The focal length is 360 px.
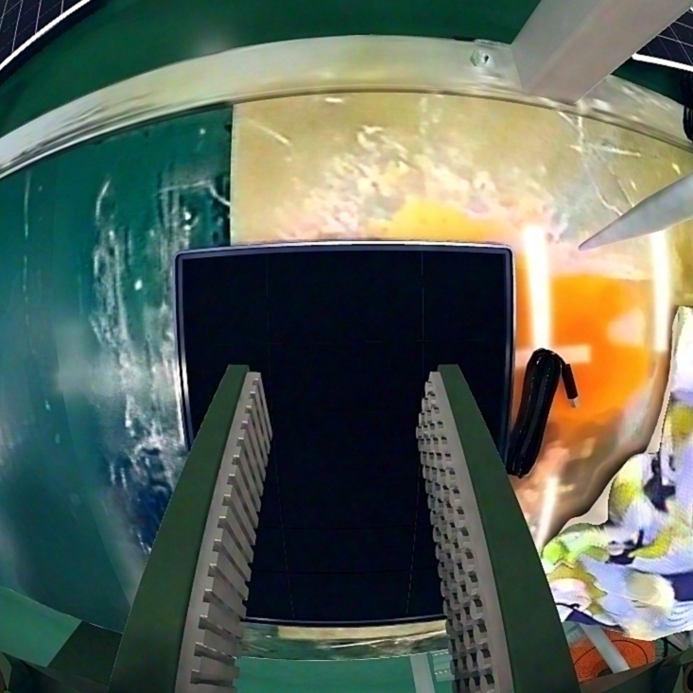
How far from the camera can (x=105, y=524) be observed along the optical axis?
178 mm

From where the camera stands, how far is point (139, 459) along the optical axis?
173 millimetres

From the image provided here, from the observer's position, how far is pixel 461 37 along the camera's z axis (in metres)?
0.142

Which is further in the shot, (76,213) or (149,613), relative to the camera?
(76,213)

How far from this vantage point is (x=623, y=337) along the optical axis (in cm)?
16.7

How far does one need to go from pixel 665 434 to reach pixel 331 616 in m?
0.232

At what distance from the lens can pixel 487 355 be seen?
0.517ft

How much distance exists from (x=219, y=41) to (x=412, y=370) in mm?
221

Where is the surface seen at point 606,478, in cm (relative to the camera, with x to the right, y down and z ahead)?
(16.3, 8.3, 17.7)

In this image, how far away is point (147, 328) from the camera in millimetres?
165

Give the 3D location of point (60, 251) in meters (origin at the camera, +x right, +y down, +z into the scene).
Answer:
(-0.166, -0.054, 0.160)

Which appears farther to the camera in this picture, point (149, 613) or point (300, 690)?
point (300, 690)

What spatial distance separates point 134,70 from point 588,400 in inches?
13.32

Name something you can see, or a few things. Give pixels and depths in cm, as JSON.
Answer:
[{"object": "grey metal post", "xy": [573, 59], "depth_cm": 10.8}, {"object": "grey metal fixture", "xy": [687, 197], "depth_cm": 6.5}]

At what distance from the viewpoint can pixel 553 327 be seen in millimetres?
166

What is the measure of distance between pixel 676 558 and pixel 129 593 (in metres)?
0.352

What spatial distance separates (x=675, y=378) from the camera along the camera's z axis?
0.159 meters

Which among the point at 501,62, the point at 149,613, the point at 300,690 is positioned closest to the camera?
the point at 149,613
